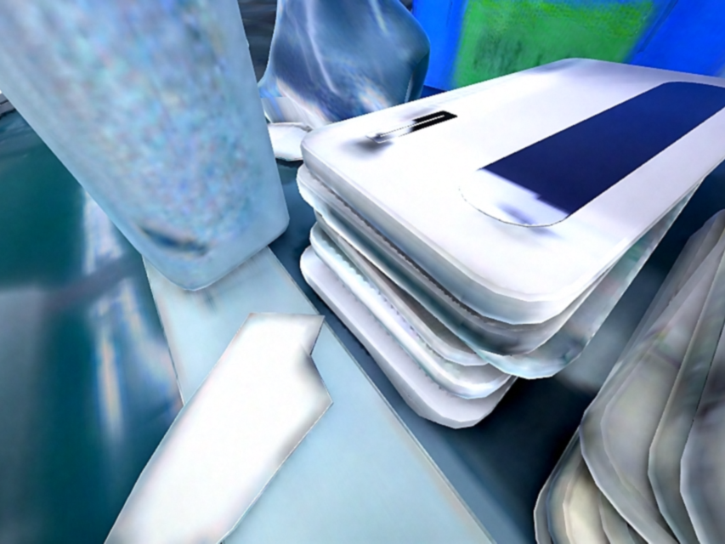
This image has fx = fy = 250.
Q: Is the white paper scrap near (263, 357) located more distant from the camera compared to the white rectangular slab near (470, 176)? Yes or no?
A: yes
Q: i need the depth for point (469, 443)
Report lengths in centimetres.
A: about 6.9 centimeters
Q: What's the distance to point (392, 340) from the camera position? Report lengths in centimetres.
A: about 7.2 centimeters
